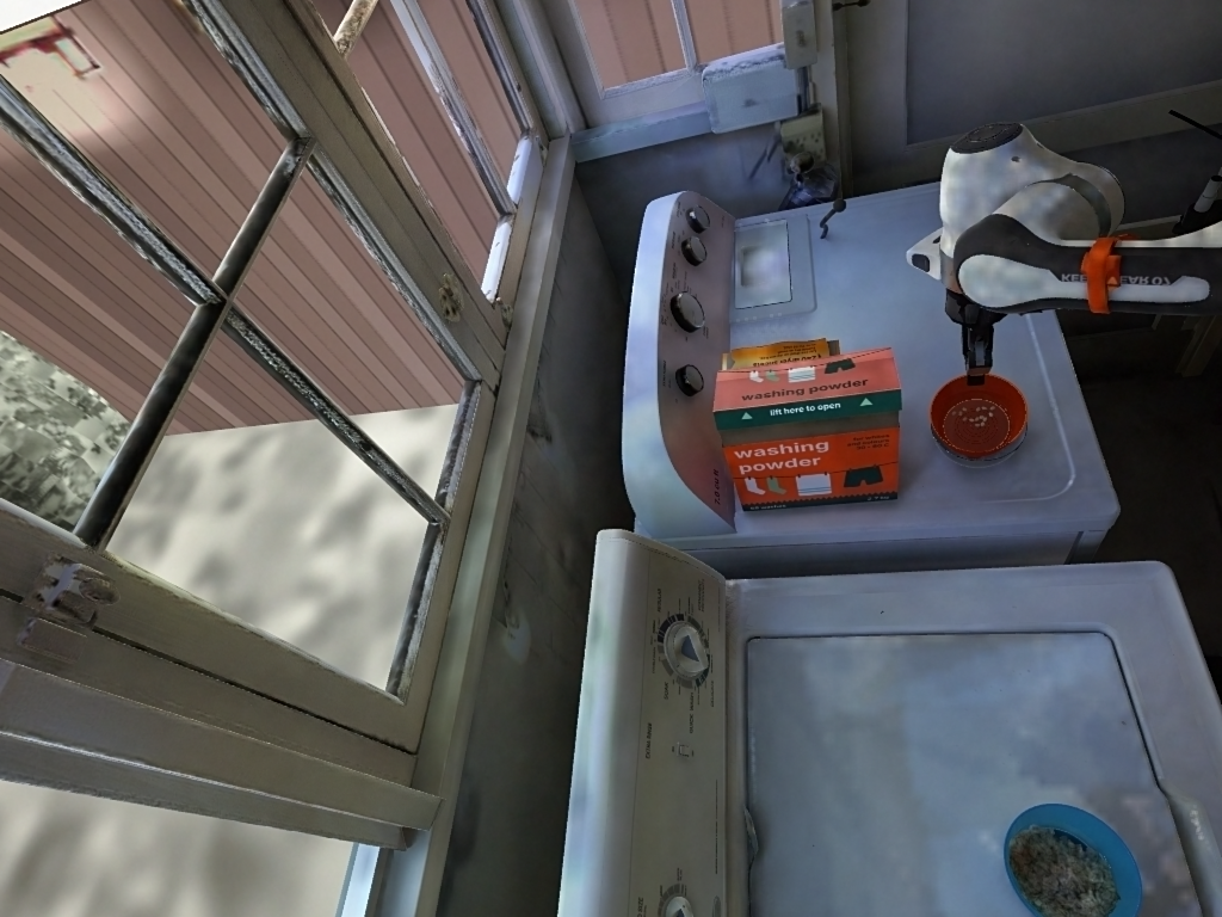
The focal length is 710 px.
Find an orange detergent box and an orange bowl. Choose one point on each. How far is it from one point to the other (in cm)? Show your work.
Orange detergent box: pixel (787, 422), depth ≈ 89.1 cm
Orange bowl: pixel (962, 408), depth ≈ 102.3 cm
Difference across the image ≈ 28.5 cm
Depth difference = 102.3 − 89.1 = 13.2 cm
Distance = √(difference across the image² + depth difference²) = √(28.5² + 13.2²) = 31.4 cm
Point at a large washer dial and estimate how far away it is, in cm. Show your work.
Location: (682, 638)
Opposite edges: (680, 624), (692, 675)
Size in the image = √((692 − 680)² + (675 − 624)²) = 52 px
Physical size ≈ 6.4 cm
Distance = focal length × physical size ÷ size in the image = 710 × 6.4 ÷ 52 = 87.4 cm
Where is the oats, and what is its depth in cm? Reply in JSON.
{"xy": [1051, 908], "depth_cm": 72.0}
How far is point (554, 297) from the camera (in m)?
1.386
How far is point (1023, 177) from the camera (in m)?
0.735
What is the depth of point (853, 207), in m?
1.376
